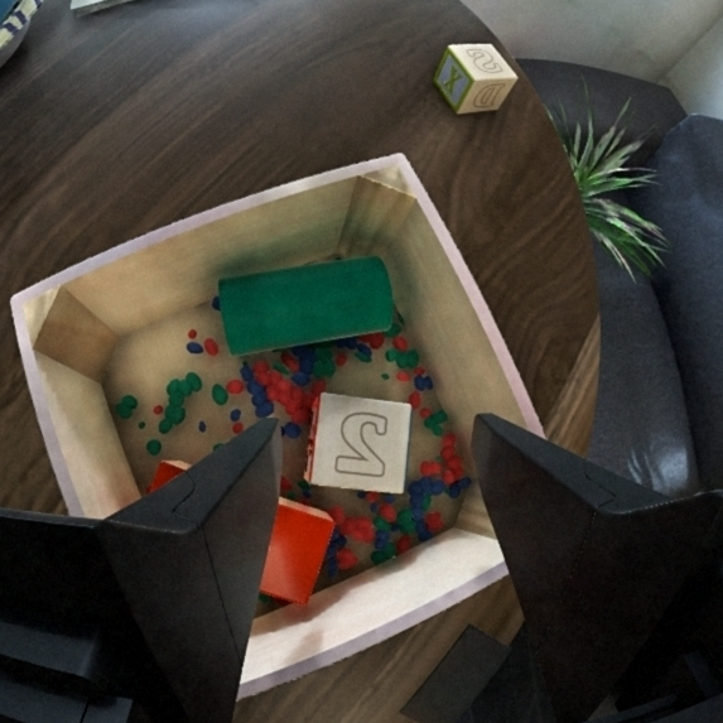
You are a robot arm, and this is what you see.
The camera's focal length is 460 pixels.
- the loose beads at 418,526 distance to camera (m): 0.168
- estimated depth of the green block at 314,311 (m): 0.155
- straight-line distance the green block at 314,311 to the spot at 101,459 (m): 0.087
- Euclidean the spot at 279,297–the potted plant at 603,205 (m): 0.927
- camera-nearest of the potted plant at 603,205 and the spot at 423,717: spot at 423,717
- the spot at 504,626 depth value (m): 0.173
- distance from camera to the spot at 101,459 (m): 0.131
- nearest to cam (the spot at 486,222|the spot at 279,297): spot at 279,297
